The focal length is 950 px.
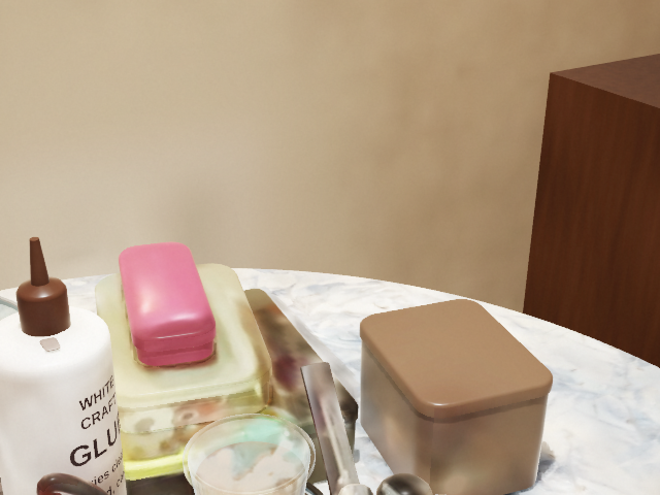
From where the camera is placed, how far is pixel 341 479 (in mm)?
569

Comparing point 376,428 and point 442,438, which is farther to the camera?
point 376,428

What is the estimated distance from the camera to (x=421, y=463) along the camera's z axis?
30.05 inches

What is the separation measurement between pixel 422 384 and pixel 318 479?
0.13m

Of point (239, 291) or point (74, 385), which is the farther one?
point (239, 291)

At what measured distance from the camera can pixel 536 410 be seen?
771 millimetres

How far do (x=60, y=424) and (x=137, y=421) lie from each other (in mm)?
159

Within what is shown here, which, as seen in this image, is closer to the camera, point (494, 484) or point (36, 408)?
point (36, 408)

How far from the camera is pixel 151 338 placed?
760 mm

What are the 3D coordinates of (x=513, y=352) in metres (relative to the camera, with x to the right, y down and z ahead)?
(0.154, 0.088, 0.801)

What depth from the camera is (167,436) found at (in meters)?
0.76

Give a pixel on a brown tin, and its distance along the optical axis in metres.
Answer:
[422,360], 0.788 metres

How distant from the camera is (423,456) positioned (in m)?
0.76

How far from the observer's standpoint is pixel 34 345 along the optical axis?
594mm

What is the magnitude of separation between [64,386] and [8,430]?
51 mm

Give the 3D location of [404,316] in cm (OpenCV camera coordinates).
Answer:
(6.7, 6.2, 85.4)

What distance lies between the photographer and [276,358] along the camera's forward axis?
86.3 centimetres

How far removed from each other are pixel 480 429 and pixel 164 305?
11.04 inches

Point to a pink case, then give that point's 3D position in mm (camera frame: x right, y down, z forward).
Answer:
[168, 271], at (-146, 22, 861)
